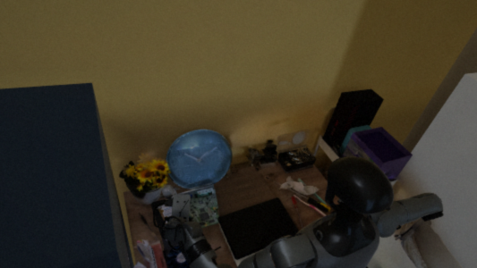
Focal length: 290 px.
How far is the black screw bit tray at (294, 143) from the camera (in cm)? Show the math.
True size ≈ 17.4 cm
Opposite edges: (290, 133), (299, 170)
Size in the image = √((299 − 290)² + (170 − 133)²) = 38 px
Distance from the camera = focal length × true size ÷ size in the image = 290 × 17.4 ÷ 38 = 132.8 cm
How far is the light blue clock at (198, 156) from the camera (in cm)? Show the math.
True size ≈ 22.2 cm
Opposite edges: (192, 131), (205, 185)
Size in the image = √((205 − 192)² + (185 − 131)²) = 56 px
Distance from the camera = focal length × true size ÷ size in the image = 290 × 22.2 ÷ 56 = 115.0 cm
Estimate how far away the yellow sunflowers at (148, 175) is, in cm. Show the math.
True size ≈ 13.6 cm
Opposite edges: (138, 160), (161, 192)
Size in the image = √((161 − 138)² + (192 − 160)²) = 39 px
Distance from the camera = focal length × true size ÷ size in the image = 290 × 13.6 ÷ 39 = 101.1 cm
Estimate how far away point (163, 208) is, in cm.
102.3
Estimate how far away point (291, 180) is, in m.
1.275
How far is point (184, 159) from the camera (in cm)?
109.2
